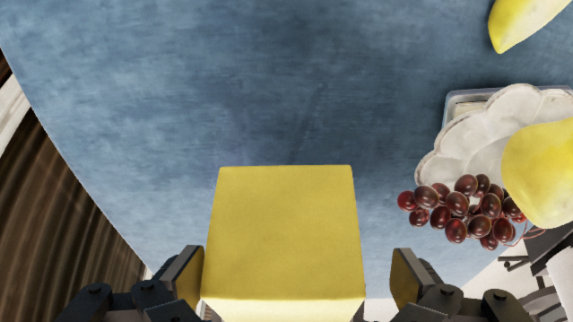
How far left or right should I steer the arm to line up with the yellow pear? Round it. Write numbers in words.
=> Sixteen centimetres to the right
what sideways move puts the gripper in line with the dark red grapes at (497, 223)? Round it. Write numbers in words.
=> Seventeen centimetres to the right
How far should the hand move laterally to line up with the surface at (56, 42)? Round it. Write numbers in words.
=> Eighteen centimetres to the left
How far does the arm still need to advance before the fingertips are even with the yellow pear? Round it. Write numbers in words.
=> Three centimetres
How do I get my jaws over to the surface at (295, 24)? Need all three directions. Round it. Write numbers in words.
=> Zero centimetres to the left / twelve centimetres up / seven centimetres forward
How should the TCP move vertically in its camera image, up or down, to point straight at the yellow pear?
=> Up
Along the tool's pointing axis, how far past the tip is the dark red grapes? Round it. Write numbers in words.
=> Ten centimetres
